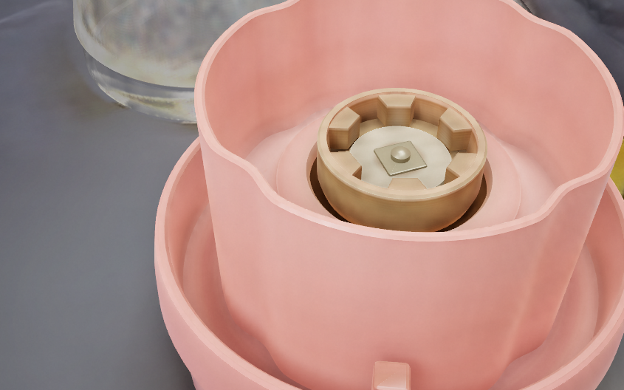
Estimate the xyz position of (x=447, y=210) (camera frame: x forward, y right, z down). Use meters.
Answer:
(0.163, 0.027, 0.003)

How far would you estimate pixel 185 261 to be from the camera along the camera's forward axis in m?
0.20

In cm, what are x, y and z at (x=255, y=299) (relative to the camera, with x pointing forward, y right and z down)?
(17.0, -1.2, 2.2)

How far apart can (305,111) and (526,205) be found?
61 mm

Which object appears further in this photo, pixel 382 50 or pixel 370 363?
pixel 382 50

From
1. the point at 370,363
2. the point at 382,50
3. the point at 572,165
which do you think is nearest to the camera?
the point at 370,363

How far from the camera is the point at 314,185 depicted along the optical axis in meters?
0.18

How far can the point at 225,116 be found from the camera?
7.14 inches

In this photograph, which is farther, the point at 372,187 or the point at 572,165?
the point at 572,165

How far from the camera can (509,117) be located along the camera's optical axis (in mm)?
197

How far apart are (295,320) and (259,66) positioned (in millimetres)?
63

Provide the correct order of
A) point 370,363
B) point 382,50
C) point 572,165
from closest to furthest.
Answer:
point 370,363, point 572,165, point 382,50

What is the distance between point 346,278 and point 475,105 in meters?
0.08

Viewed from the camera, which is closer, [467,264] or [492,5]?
[467,264]

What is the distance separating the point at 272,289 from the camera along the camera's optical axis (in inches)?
6.15

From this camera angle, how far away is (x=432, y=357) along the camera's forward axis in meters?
0.15

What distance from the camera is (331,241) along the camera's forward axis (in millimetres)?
136

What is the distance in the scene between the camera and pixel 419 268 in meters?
0.14

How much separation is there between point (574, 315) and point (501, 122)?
0.163 feet

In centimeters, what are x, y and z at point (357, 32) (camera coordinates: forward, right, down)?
(19.8, 1.1, -3.9)

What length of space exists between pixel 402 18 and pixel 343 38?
0.050ft

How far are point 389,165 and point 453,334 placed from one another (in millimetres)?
40

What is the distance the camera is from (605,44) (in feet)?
0.72
